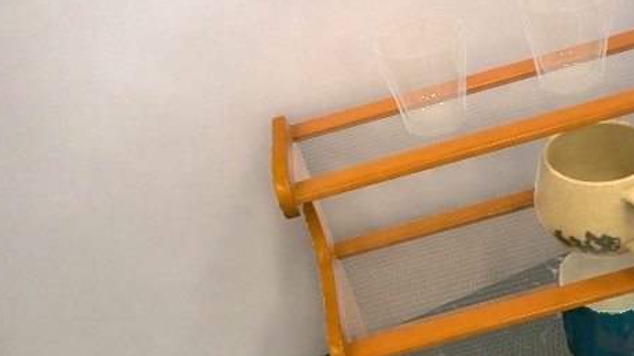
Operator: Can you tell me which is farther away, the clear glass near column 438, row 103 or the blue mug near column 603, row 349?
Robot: The farther one is the blue mug.
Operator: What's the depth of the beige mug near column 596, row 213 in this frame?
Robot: Approximately 18.4 inches.
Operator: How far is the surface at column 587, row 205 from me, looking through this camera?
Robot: About 18.4 inches.
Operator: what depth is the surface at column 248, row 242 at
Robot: About 24.5 inches.
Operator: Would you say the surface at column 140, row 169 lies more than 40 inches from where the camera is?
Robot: No
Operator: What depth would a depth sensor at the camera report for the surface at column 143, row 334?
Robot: The depth is 25.6 inches.
